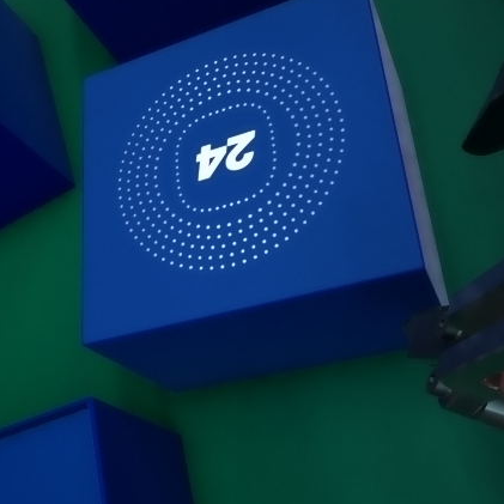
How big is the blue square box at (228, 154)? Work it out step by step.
Actual span: about 14.3 cm
Edges: (202, 33), (276, 373)
Span in the image = sqrt((276 - 202)^2 + (373 - 33)^2) = 348 px
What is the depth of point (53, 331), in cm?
38.1
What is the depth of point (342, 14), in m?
0.277
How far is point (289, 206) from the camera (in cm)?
25.7
